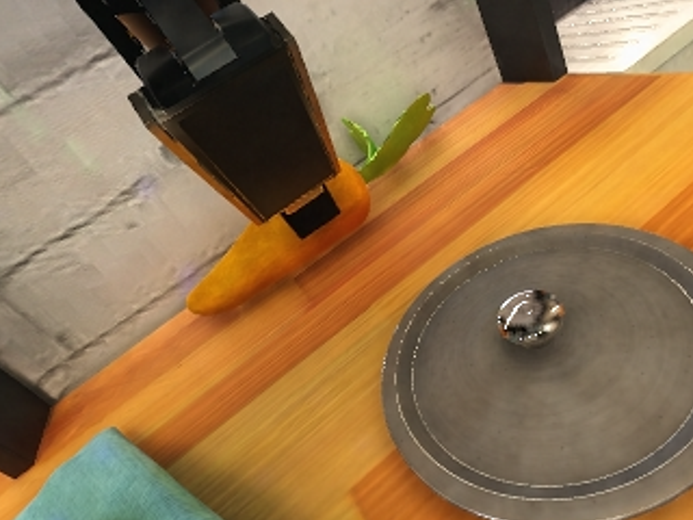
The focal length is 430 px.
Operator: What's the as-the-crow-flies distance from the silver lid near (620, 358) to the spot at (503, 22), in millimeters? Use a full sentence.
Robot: A string stretched from the silver lid near (620, 358) to the spot at (503, 22) would measure 229mm.
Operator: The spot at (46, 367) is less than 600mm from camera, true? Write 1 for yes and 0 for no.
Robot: 1
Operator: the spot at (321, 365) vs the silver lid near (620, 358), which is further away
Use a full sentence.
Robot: Between the spot at (321, 365) and the silver lid near (620, 358), the one lying at greater depth is the spot at (321, 365).
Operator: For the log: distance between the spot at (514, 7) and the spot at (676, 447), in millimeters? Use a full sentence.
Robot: The segment joining the spot at (514, 7) and the spot at (676, 447) has a length of 244mm.
